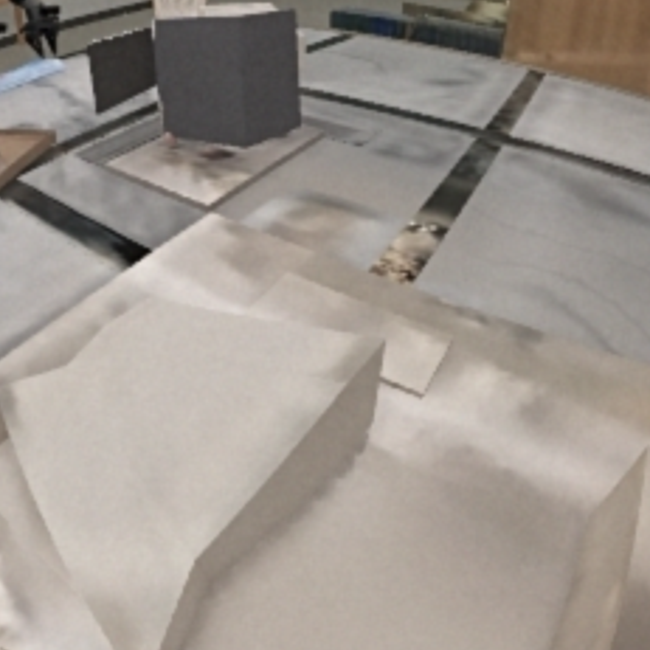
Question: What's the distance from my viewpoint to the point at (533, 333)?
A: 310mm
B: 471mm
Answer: B

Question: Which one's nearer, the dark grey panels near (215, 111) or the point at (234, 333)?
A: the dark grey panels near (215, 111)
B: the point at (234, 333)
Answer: B

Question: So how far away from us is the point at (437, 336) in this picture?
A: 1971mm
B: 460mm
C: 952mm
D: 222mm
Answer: B

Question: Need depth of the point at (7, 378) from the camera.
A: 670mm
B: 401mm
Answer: B

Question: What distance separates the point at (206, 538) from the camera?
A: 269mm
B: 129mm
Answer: A

